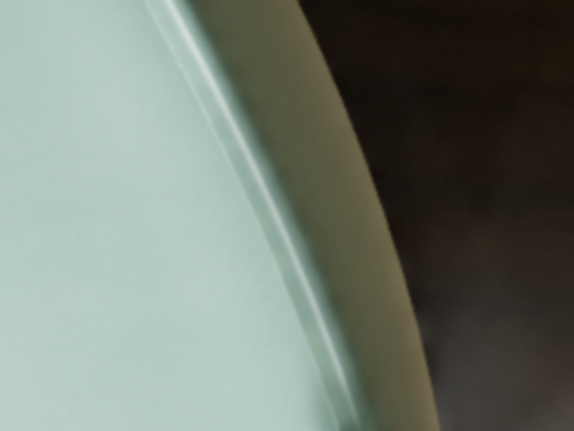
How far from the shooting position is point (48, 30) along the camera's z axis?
99 millimetres

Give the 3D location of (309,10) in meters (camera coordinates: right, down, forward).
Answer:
(0.002, -0.016, 0.130)

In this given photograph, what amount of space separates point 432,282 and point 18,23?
52mm

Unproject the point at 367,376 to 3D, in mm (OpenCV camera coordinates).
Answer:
(4, 7, 74)

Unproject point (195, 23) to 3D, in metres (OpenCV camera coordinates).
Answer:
(-0.004, -0.008, 0.069)

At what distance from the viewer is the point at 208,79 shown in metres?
0.070

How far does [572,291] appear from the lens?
13.6 cm

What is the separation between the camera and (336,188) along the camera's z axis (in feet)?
0.253

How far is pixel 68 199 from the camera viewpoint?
105mm

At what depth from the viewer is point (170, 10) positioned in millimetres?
69

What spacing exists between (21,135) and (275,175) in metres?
0.038

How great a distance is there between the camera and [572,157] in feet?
0.425

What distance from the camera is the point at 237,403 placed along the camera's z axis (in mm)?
106

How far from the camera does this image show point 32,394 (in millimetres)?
115
